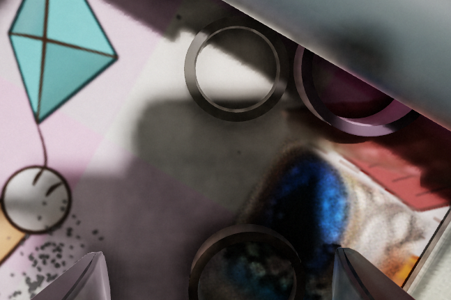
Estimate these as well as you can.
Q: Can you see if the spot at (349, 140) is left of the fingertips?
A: No.
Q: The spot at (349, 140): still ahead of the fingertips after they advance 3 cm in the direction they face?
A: No.
